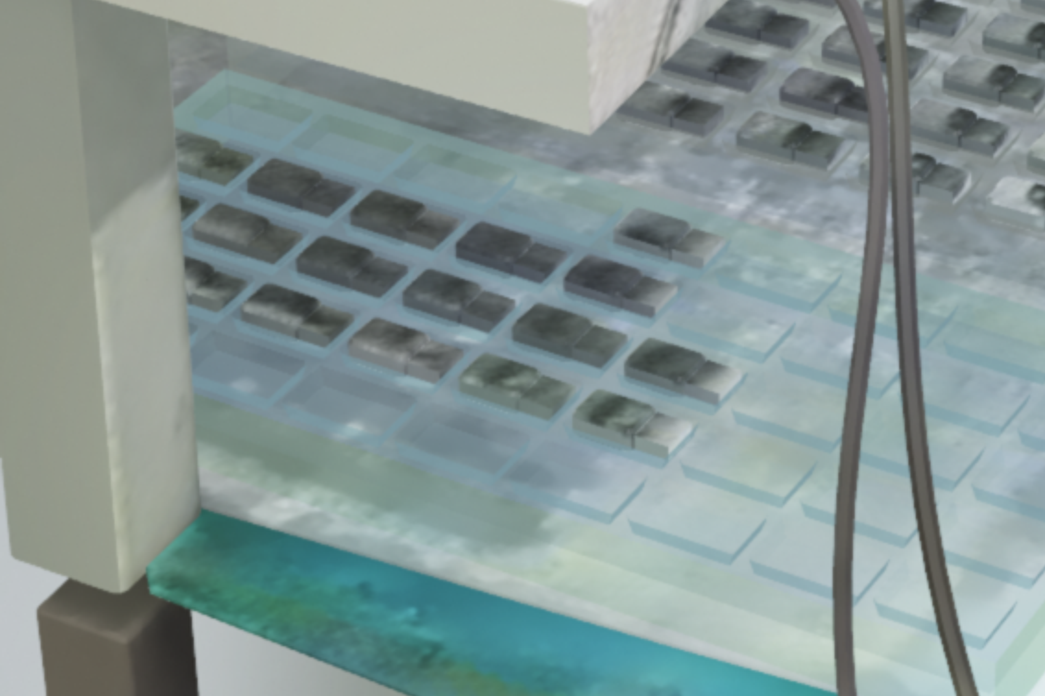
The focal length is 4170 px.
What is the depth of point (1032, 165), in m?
1.16
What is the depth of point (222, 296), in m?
1.13
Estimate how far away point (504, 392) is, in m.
1.09
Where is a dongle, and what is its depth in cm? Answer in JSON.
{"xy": [624, 421], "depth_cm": 107.4}
